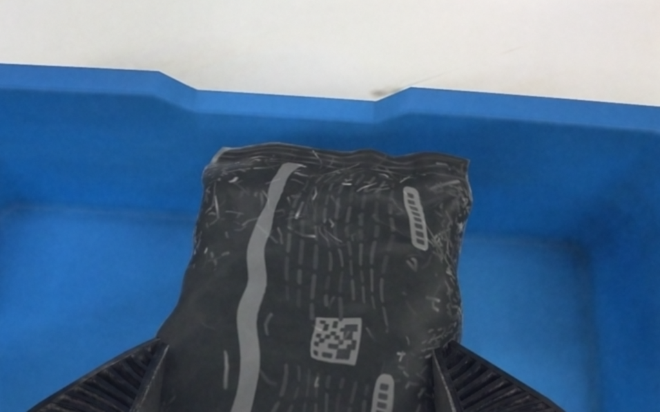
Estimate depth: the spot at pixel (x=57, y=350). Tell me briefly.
Approximately 265 millimetres.
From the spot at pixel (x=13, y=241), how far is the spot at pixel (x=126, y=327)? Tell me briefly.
Looks like 68 millimetres.
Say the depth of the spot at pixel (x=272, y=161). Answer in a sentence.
It's about 189 millimetres away.
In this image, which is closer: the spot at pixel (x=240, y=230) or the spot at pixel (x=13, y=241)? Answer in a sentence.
The spot at pixel (x=240, y=230) is closer to the camera.
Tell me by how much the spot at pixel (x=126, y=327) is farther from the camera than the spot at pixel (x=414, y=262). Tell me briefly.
109 millimetres farther.
